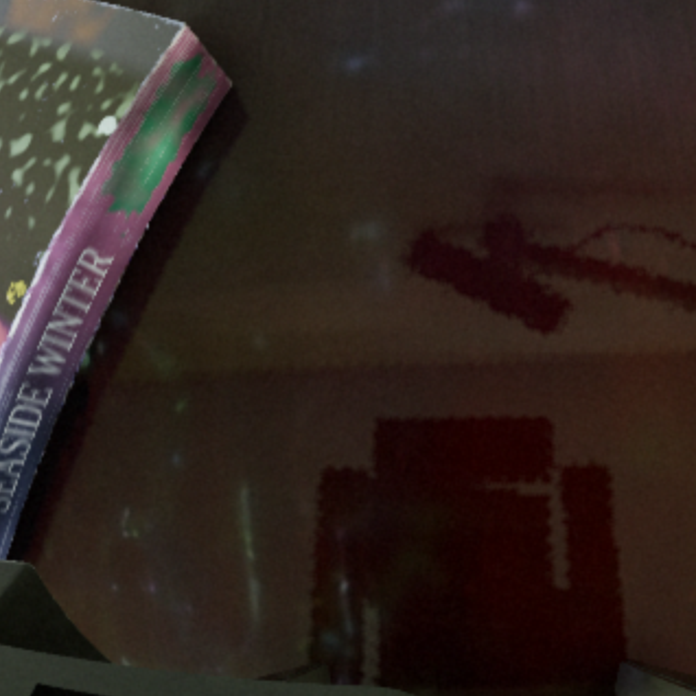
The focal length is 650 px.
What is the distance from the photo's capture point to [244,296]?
0.568ft

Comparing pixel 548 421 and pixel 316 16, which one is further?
pixel 316 16

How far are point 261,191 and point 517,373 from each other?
0.08 m

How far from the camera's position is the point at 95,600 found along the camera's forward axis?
0.558ft

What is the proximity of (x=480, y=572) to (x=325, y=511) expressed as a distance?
0.04 metres

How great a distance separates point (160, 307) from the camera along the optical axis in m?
0.18

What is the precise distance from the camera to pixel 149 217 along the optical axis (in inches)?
7.10

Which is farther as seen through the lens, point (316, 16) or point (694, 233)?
point (316, 16)

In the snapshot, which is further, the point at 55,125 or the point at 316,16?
the point at 316,16

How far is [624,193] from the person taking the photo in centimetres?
15.9

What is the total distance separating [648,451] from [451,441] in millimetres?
50

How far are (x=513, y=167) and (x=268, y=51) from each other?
3.22 inches

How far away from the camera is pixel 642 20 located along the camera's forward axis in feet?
0.54

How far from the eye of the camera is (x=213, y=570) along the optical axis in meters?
0.17

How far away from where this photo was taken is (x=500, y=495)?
154mm

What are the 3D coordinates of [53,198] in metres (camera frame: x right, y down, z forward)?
(-0.077, -0.039, 0.156)

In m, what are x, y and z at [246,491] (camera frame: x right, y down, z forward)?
(-0.027, 0.036, 0.166)

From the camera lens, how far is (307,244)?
0.564 feet

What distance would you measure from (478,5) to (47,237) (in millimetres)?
135

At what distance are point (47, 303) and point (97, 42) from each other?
2.84 inches

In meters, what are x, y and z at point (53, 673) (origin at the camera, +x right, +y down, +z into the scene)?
(-0.023, 0.023, 0.041)
